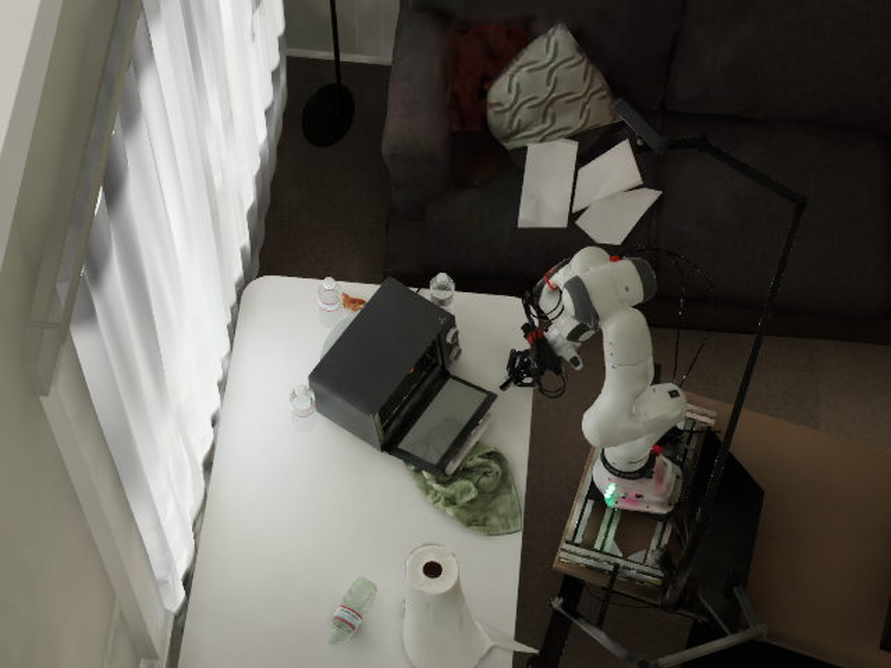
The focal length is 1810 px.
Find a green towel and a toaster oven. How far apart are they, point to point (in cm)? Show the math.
Green towel: pixel (482, 478), depth ≈ 455.0 cm
Toaster oven: pixel (436, 430), depth ≈ 458.3 cm
Difference in the image plane ≈ 16.5 cm
Depth difference = 458.3 − 455.0 = 3.3 cm
Straight-line distance = √(difference in the image plane² + depth difference²) = √(16.5² + 3.3²) = 16.8 cm
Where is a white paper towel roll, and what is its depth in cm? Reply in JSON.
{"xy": [436, 615], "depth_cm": 418.0}
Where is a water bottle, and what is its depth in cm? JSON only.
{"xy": [333, 304], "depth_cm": 466.2}
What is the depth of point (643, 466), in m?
4.396
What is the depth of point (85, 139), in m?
3.158
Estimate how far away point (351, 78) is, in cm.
609.5
